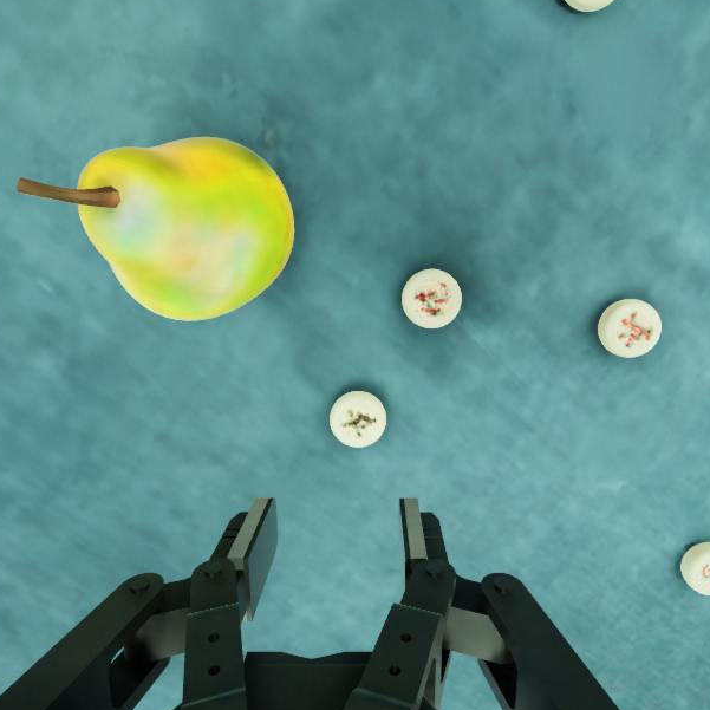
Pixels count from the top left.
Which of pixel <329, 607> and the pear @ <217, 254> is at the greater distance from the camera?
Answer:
Pixel <329, 607> is further.
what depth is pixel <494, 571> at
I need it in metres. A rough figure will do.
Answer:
Estimated at 0.26m.
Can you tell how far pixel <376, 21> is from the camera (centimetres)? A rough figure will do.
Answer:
Its depth is about 20cm.
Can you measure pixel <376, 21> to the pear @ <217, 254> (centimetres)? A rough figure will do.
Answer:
Best guess: 12cm.
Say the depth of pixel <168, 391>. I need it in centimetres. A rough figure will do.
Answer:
About 24cm.
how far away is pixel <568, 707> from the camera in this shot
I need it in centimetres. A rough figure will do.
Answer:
Around 11cm.
